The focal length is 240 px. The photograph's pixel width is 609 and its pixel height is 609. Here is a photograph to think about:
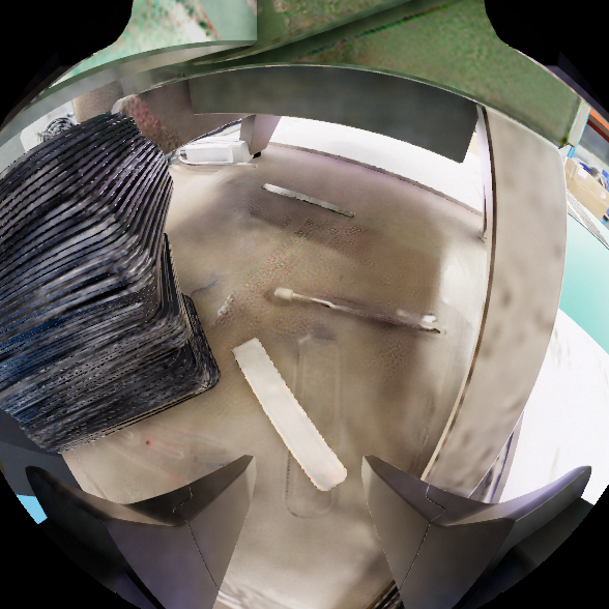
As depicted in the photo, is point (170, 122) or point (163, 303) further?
point (170, 122)

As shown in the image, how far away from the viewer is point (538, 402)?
6.9 centimetres

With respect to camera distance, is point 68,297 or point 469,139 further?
point 469,139

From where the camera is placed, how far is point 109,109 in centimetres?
9.8

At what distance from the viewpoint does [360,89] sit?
8.3 cm

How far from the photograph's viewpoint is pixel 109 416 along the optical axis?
0.302 feet

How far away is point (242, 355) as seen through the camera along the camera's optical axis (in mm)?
137

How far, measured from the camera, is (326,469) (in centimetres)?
10.2

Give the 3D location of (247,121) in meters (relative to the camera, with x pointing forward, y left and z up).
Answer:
(0.237, 0.073, 0.227)

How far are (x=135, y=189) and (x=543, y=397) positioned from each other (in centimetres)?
18.7

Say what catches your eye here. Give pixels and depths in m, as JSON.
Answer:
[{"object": "white stick", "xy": [271, 402], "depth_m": 0.122}]

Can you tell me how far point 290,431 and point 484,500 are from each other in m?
0.100

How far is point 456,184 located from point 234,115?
1.007 ft

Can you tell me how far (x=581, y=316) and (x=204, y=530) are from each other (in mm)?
393

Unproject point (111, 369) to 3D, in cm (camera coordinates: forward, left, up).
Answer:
(8.4, 8.8, -3.0)

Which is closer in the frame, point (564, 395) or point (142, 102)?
point (564, 395)

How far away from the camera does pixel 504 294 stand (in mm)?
46

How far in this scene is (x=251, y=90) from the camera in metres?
0.108
